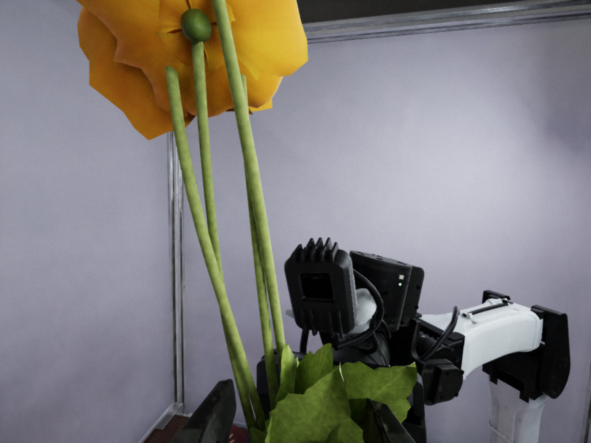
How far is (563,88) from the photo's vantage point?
1.816ft

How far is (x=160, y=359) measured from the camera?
727mm

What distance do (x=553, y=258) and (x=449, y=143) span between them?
340 mm

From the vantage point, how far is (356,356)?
19.0cm

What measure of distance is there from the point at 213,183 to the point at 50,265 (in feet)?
1.265

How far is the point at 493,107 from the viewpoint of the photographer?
22.89 inches

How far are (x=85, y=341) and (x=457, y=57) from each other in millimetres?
982

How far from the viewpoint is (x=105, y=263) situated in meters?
0.551

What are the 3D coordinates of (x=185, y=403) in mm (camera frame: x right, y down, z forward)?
(-338, 560, 808)

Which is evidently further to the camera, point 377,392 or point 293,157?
point 293,157

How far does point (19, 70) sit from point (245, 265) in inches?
21.98

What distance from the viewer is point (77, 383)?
0.503m

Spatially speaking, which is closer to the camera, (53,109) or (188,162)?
(188,162)

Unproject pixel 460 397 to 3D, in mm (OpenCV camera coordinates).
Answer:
(409, 434, 650)

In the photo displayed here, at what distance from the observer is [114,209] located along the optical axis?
0.566 metres

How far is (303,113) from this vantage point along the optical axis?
2.184 feet

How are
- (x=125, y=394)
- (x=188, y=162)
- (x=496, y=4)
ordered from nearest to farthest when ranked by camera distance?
(x=188, y=162)
(x=496, y=4)
(x=125, y=394)
